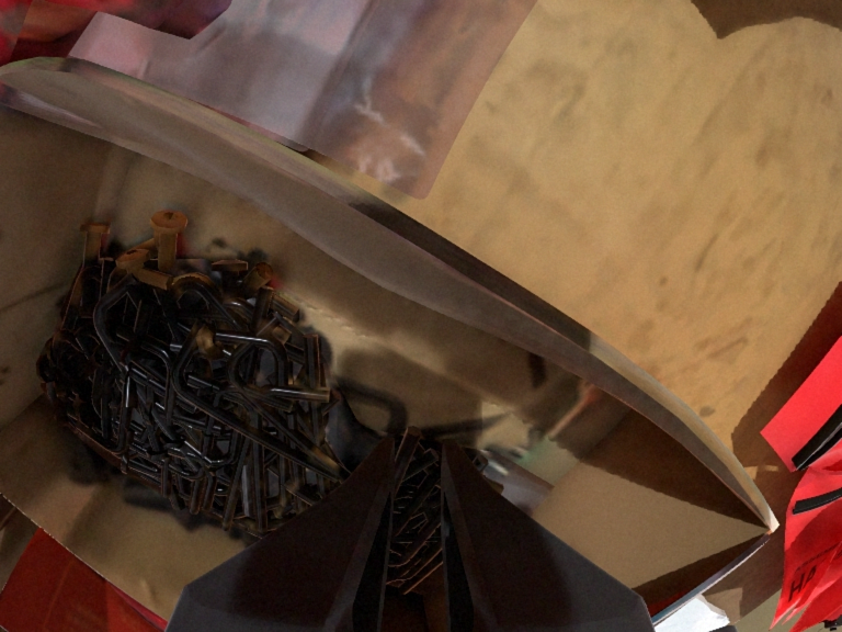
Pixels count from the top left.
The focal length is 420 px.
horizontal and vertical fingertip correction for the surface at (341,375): Left 2.4 cm and up 1.4 cm
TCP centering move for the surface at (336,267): Left 2.3 cm and up 4.8 cm
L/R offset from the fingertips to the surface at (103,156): Left 9.4 cm
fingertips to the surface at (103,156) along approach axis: 1.5 cm
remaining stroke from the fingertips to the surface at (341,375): 1.9 cm
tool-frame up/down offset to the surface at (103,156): Up 8.7 cm
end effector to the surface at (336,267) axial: 2.0 cm
